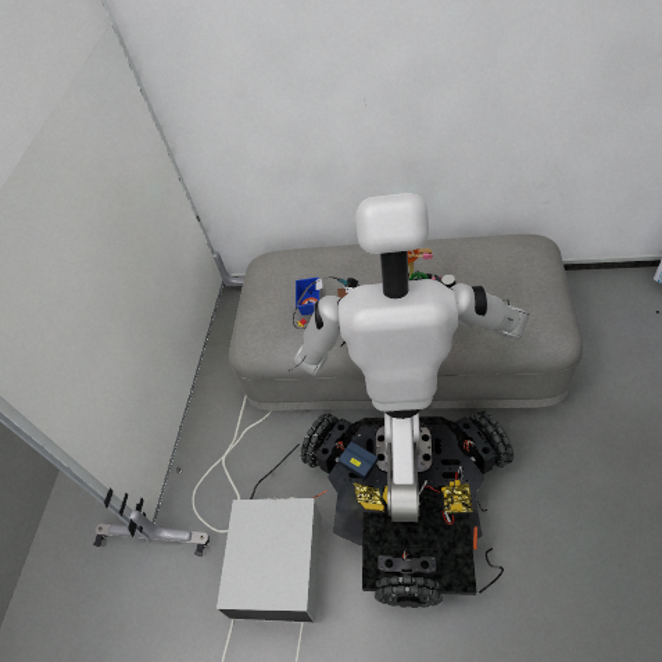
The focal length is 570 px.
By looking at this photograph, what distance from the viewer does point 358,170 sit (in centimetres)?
212.5

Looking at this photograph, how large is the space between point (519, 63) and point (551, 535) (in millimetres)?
1444

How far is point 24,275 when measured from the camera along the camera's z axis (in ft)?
4.332

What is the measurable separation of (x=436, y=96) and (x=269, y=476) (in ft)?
4.592

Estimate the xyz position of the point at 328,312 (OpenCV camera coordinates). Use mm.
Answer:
(-8, -44, 1436)

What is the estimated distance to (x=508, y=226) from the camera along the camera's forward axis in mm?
2289

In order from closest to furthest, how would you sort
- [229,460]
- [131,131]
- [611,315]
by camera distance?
1. [131,131]
2. [229,460]
3. [611,315]

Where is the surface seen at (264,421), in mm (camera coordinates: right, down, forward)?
(-258, 348, 2185)

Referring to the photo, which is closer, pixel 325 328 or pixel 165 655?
pixel 325 328

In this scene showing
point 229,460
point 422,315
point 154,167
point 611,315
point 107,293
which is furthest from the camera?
point 611,315

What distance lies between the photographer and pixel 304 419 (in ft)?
7.105

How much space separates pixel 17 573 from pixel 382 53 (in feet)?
6.939

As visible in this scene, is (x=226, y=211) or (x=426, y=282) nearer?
(x=426, y=282)

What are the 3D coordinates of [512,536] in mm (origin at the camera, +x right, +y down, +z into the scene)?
(568, 646, 1808)

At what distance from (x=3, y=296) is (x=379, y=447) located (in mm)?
1196

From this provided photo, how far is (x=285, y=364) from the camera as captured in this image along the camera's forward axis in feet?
6.388

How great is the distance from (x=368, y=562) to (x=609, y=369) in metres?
1.139

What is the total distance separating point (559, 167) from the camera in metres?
2.061

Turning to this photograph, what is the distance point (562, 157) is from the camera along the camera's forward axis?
2.030 metres

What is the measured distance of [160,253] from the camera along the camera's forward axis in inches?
78.12

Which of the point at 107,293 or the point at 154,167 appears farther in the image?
the point at 154,167

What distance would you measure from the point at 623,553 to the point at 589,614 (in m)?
0.219

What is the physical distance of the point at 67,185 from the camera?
1485mm
